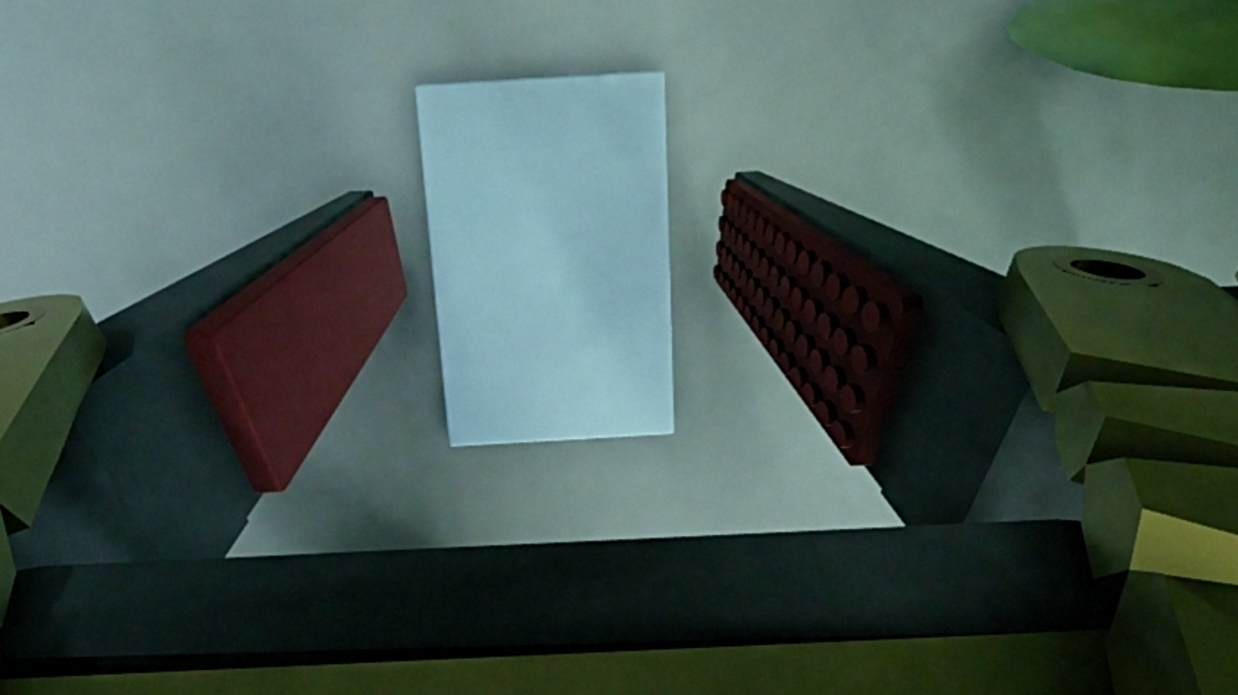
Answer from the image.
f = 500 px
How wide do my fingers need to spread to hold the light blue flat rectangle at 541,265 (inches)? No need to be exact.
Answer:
Roughly 2 inches.
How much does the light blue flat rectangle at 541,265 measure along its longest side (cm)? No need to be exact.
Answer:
Roughly 8 centimeters.
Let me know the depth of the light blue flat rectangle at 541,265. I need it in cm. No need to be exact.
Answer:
Roughly 12 centimeters.
